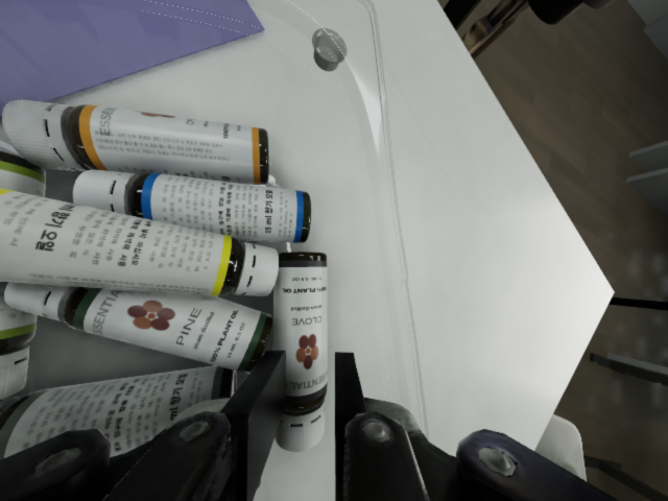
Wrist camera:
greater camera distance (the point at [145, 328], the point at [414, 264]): the point at [414, 264]
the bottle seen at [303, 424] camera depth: 9 cm
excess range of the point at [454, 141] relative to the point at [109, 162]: 8 cm
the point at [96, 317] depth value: 7 cm
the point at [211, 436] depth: 4 cm
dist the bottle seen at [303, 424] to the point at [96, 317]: 8 cm
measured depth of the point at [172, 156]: 8 cm
